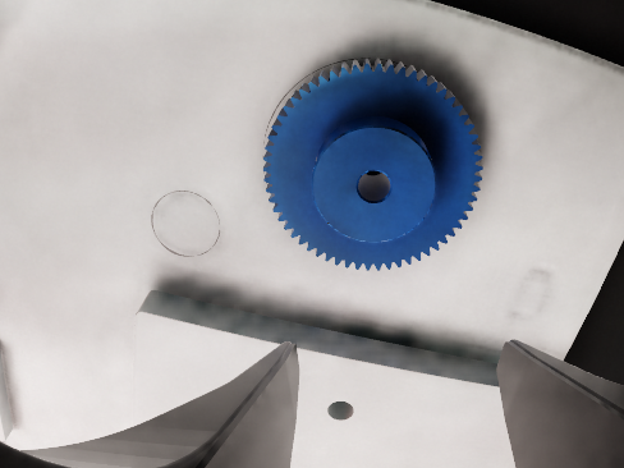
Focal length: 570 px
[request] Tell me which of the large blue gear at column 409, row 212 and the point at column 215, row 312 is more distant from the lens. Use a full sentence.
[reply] Comparing the large blue gear at column 409, row 212 with the point at column 215, row 312, the object at greater depth is the point at column 215, row 312.
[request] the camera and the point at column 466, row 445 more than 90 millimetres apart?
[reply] Yes
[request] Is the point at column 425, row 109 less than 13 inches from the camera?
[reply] Yes
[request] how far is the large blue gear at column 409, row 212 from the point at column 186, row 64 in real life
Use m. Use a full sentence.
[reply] The estimated distance from the large blue gear at column 409, row 212 to the point at column 186, row 64 is 0.077 metres.
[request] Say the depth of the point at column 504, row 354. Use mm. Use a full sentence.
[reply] The point at column 504, row 354 sits 122 millimetres from the camera.
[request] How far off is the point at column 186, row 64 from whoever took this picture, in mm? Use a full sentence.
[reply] From where the picture was taken, the point at column 186, row 64 is about 160 millimetres away.
